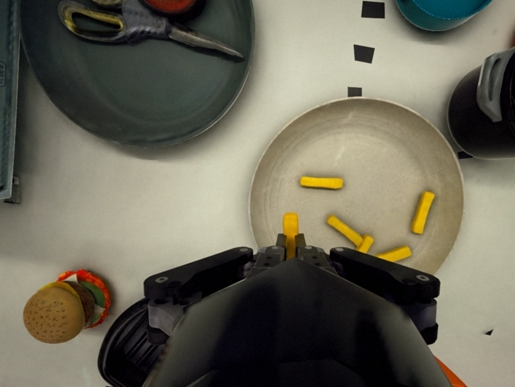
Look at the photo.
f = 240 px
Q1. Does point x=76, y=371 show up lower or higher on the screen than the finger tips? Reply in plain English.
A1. Point x=76, y=371 is lower in the camera image.

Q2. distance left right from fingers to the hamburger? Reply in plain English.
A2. Laterally, the hamburger lies away from the gripper tips by 251mm to the left.

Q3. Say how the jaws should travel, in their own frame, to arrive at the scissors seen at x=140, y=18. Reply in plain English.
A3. To bring the fingertips to the scissors, the gripper must move 169mm to the left, 231mm up and 101mm forward.

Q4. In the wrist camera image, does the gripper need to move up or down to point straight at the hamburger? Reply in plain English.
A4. In the gripper's camera frame, the direction toward the hamburger is down.

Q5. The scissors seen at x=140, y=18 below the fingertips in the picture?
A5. No.

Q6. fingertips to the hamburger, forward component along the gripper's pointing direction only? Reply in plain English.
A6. Along the gripper's pointing direction, the hamburger lies ahead of the fingertips by 71mm.

